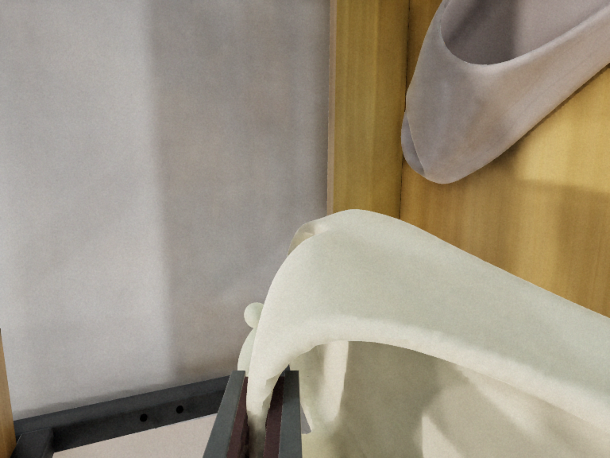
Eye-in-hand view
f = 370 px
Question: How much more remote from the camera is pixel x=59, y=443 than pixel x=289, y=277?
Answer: 21.6cm.

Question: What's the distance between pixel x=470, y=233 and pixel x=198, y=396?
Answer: 29.4cm.

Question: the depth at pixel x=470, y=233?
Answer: 30.3cm.

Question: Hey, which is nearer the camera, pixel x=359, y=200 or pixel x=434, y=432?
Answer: Pixel x=434, y=432.

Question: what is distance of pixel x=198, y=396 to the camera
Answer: 36.3cm.

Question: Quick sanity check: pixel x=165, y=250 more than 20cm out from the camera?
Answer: Yes.

